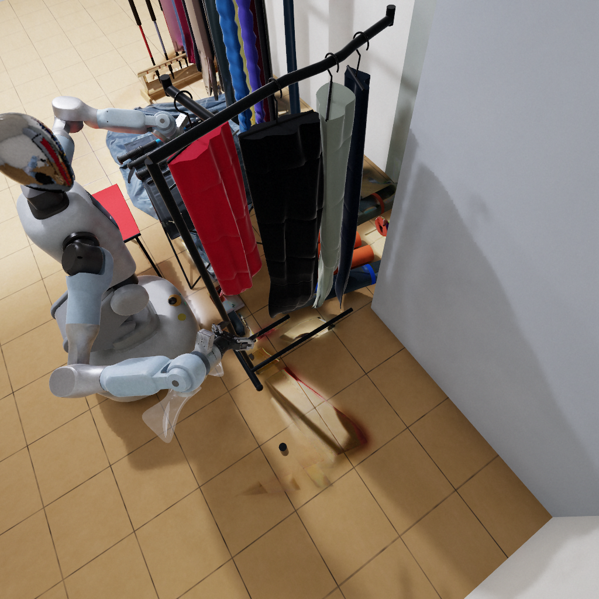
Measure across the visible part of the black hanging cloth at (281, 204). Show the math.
Real size ≈ 23.7 cm
Edges: (253, 209), (323, 197)
Size in pixels = √((323 - 253)² + (209 - 197)²) = 71 px
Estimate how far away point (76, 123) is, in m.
1.519
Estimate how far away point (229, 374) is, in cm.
193.5
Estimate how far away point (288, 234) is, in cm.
140.4
